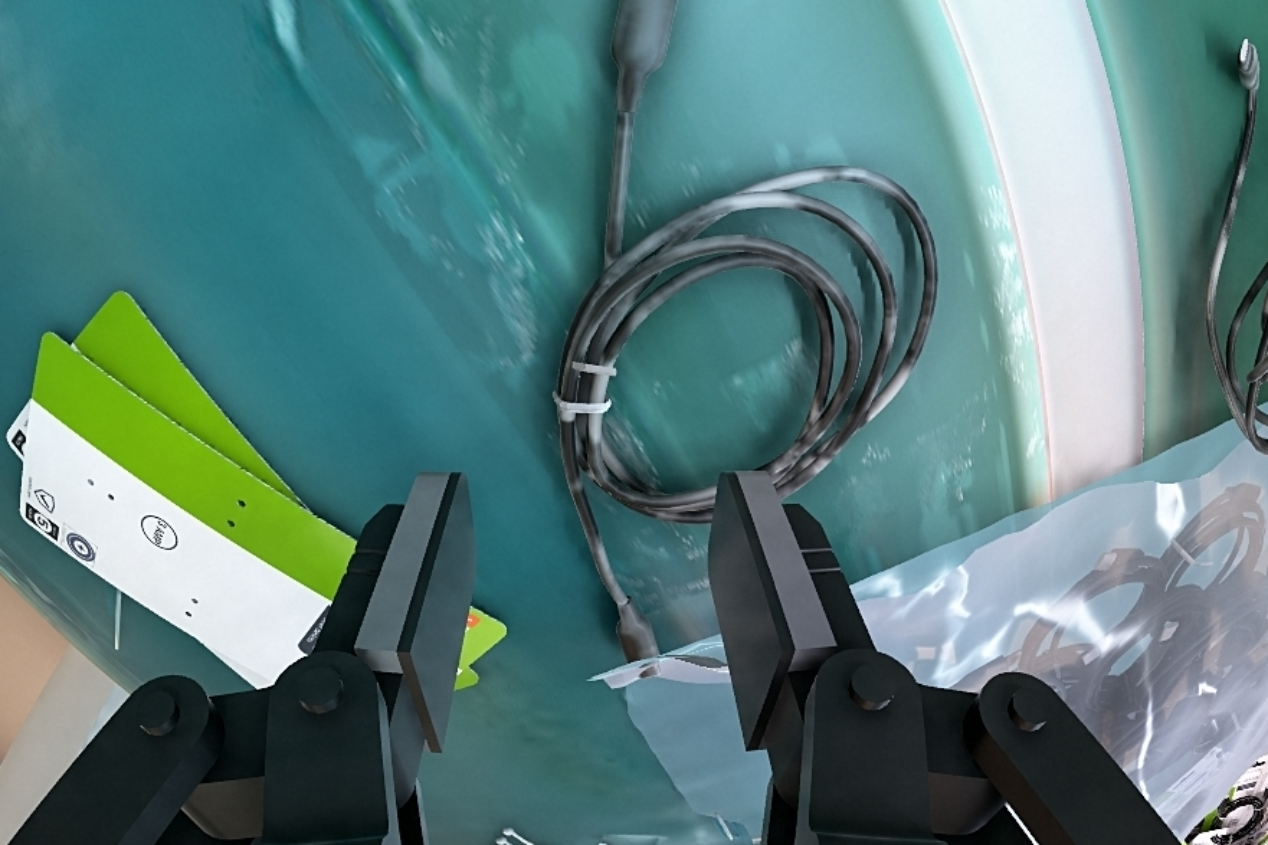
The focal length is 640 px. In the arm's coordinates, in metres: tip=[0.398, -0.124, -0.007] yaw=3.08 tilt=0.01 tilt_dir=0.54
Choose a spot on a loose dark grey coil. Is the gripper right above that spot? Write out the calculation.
Loose dark grey coil: pixel (1262, 369)
Going straight down, the gripper lands at: (593, 358)
Offset right in the picture: about 0.190 m
Offset up in the picture: about 0.025 m
Picture right, in the arm's axes = (cos(yaw), sin(yaw)) = (cos(3.08), sin(3.08)) = (-0.998, 0.062)
Picture up, in the arm's axes = (-sin(yaw), cos(yaw)) = (-0.062, -0.998)
Move = offset right * picture right + offset up * picture up = 0.190 * (-0.998, 0.062) + 0.025 * (-0.062, -0.998) = (-0.191, -0.013) m
Target = tip + move = (0.398, -0.124) + (-0.191, -0.013) = (0.207, -0.137) m
Distance to move = sqrt((-0.191)^2 + (-0.013)^2) = 0.191 m
Lined up (within 0.02 m)? 0.191 >= 0.02, so no
